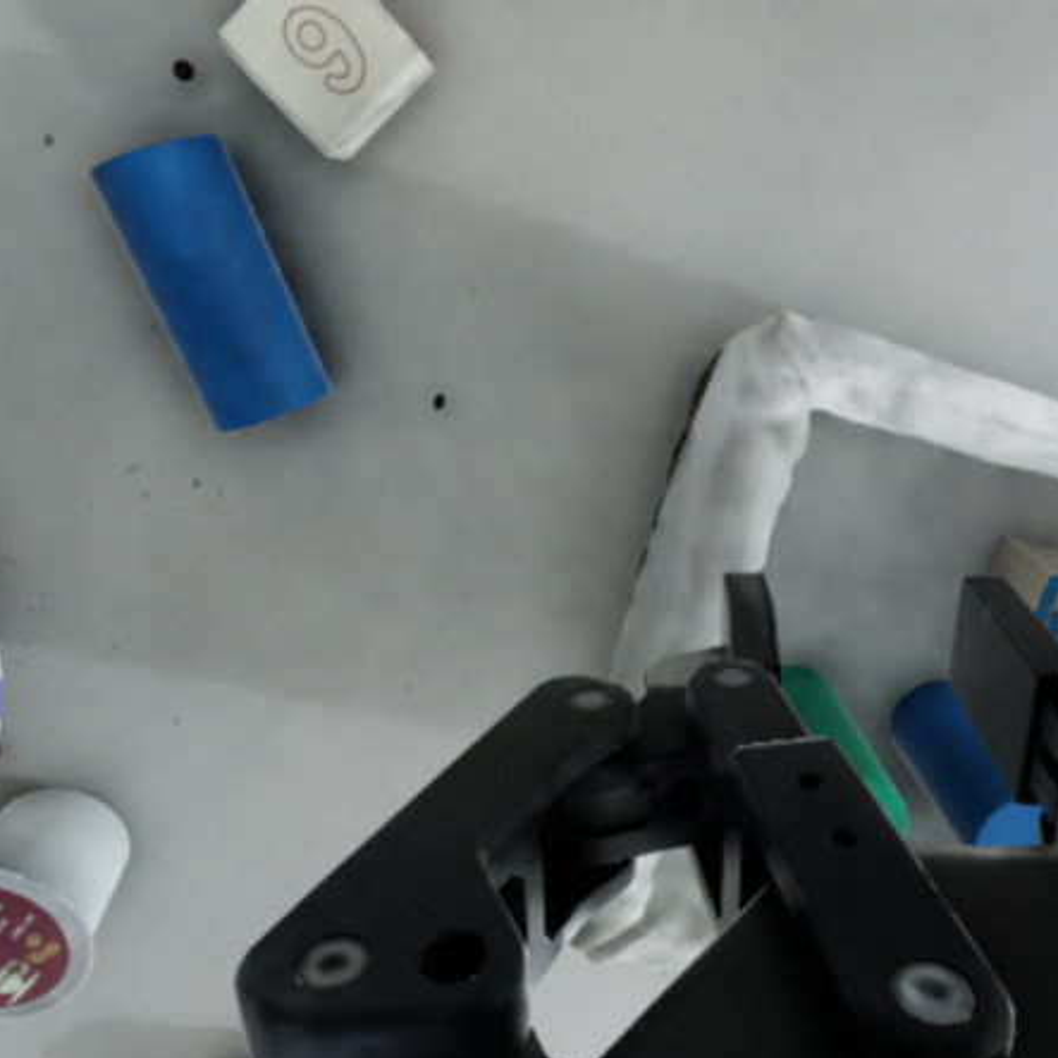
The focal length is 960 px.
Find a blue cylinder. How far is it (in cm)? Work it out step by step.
Position in the image: (237, 337)
Edges: (155, 305), (271, 254)
Size in pixels = sqrt((271 - 155)^2 + (305 - 254)^2) = 127 px
Physical size ≈ 2.8 cm
Depth = focal length * physical size / size in pixels = 960 * 2.8 / 127 = 21.2 cm
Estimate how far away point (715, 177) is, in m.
0.238
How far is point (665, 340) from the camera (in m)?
0.252
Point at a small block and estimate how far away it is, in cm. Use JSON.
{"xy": [359, 48], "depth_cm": 19.4}
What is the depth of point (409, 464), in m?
0.257
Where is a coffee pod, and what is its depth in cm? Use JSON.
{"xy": [15, 887], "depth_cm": 24.0}
